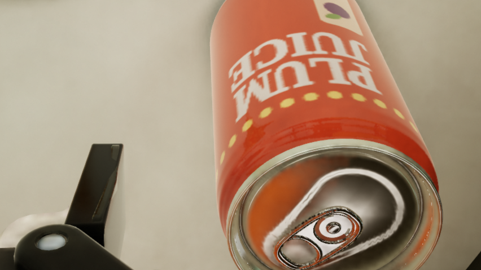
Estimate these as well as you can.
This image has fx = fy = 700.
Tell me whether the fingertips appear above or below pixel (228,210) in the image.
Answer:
The fingertips appear above pixel (228,210) in the image.
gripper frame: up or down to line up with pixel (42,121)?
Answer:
It's down in the gripper's frame.
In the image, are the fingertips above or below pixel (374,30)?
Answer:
The fingertips appear below pixel (374,30) in the image.
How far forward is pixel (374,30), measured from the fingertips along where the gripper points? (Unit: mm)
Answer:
Pixel (374,30) is 94 mm ahead.
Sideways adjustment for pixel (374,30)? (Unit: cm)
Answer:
Should be 4.2 cm right.
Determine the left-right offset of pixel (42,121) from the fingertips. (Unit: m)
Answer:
0.087 m left, approximately.
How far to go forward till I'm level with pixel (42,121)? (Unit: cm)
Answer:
About 10.3 cm along the axis.
